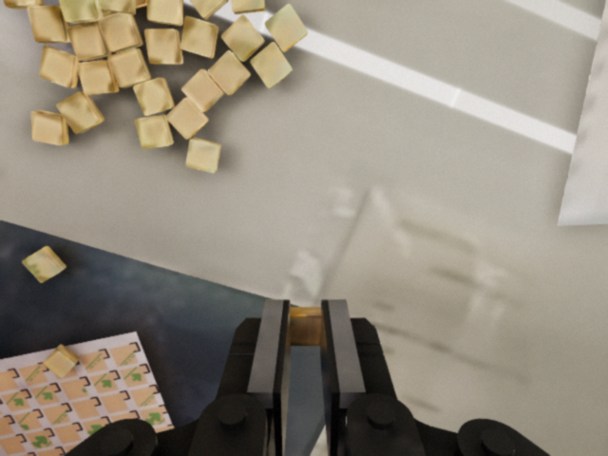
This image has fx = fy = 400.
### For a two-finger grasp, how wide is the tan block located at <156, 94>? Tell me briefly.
The tan block located at <156, 94>: about 11 mm.

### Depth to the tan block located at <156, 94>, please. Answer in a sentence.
I'd say 138 mm.

